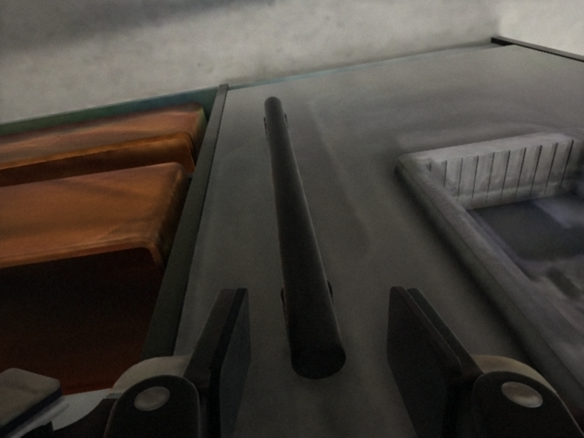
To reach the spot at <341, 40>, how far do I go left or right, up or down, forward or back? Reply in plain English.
The end effector reaches the spot at <341, 40> with its fingertips after moving 5.2 cm to the right, 14.6 cm up and 39.2 cm forward.
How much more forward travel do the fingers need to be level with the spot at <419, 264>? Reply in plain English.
Ignoring sideways offset, the spot at <419, 264> is ahead of the fingertips along the tool axis by 4.5 cm.
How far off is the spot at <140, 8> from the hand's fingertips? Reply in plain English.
The distance separating the spot at <140, 8> from the fingertips is 43.5 cm.
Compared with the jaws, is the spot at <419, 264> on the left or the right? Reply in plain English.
To reach the spot at <419, 264>, the hand has to go right.
